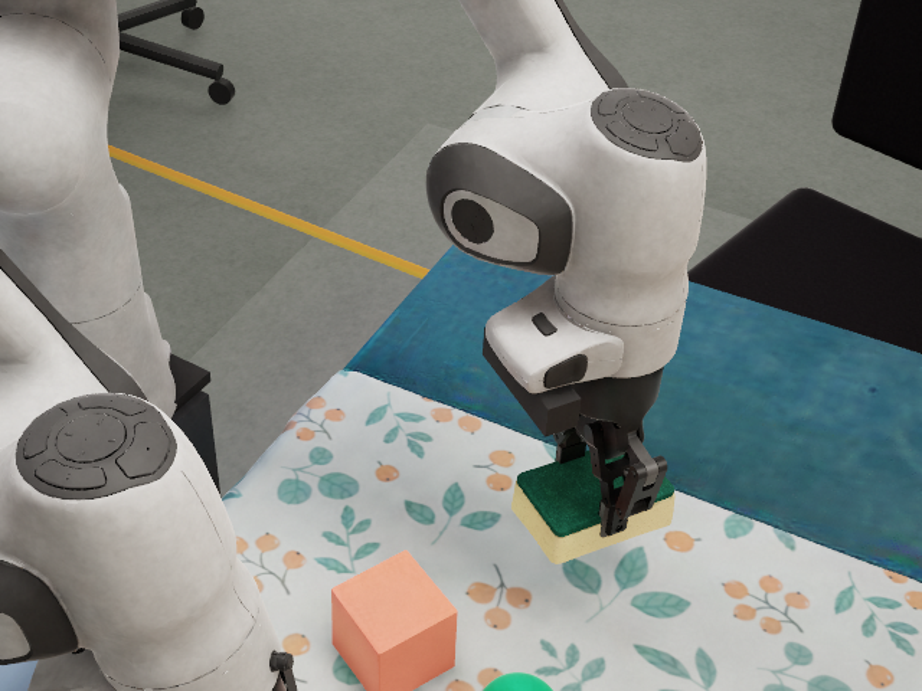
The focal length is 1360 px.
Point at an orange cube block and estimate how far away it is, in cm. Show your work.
Position in the image: (373, 609)
Opposite edges: (363, 571), (425, 682)
Span in the image = √((425 − 363)² + (682 − 571)²) = 127 px
Physical span ≈ 9.6 cm
Distance = focal length × physical span ÷ span in the image = 1360 × 9.6 ÷ 127 = 102.8 cm
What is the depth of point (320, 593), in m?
1.087
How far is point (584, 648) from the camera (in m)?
1.056
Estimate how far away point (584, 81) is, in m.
0.917
